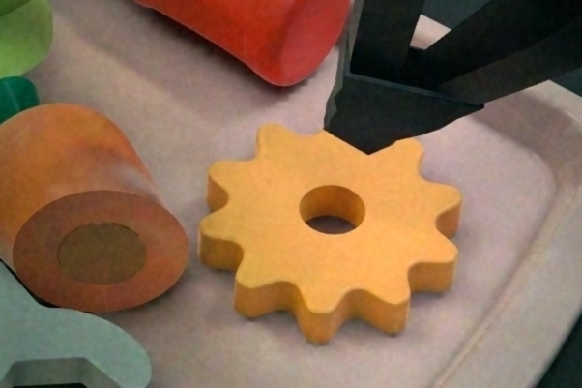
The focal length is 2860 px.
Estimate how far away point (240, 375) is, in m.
0.562
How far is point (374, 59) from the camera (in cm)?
50.3
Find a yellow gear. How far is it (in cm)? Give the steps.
Pixel: (303, 184)
Opposite edges: (200, 222), (458, 251)
Span in pixels = sqrt((458 - 200)^2 + (251 - 222)^2) = 260 px
True span: about 5.2 cm
Distance = focal length * true span / span in pixels = 2860 * 5.2 / 260 = 57.2 cm
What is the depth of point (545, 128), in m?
0.607
